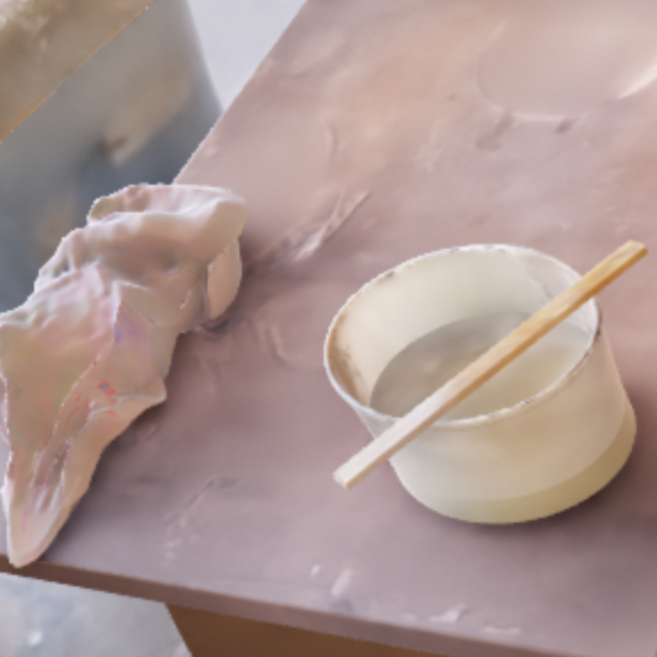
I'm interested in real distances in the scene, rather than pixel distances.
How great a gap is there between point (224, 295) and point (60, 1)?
302mm

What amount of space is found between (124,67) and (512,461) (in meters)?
0.638

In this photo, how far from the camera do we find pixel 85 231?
3.427 feet

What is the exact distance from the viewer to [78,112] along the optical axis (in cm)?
141.2

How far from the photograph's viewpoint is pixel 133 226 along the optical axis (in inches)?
41.00

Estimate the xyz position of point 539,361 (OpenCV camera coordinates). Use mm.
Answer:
(99, 16, 935)

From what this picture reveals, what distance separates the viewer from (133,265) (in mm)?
1060

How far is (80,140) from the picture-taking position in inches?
56.03

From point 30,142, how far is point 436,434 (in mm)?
614

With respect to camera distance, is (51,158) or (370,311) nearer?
(370,311)

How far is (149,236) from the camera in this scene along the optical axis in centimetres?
104.3

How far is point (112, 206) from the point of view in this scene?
1126 mm

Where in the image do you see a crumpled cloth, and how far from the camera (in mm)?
[69,409], 1022 mm

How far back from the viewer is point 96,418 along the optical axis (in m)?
1.021

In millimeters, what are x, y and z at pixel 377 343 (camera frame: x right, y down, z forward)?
(24, 7, 961)

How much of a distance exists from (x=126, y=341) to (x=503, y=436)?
9.32 inches
